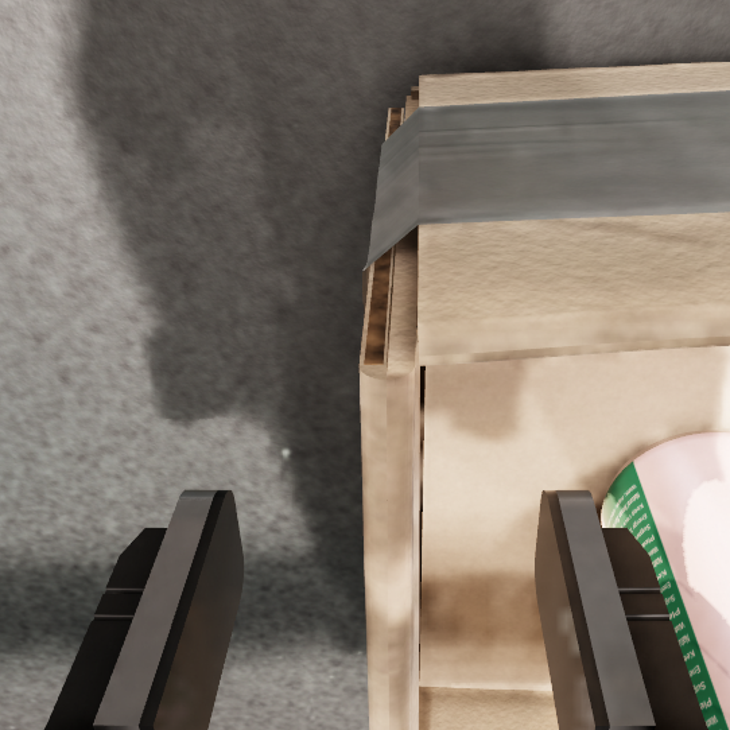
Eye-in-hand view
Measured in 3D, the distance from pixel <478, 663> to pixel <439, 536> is 53 mm.
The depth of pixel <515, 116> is 124 mm.
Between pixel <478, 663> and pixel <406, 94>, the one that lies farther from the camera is pixel <478, 663>.
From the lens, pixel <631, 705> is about 91 mm away.
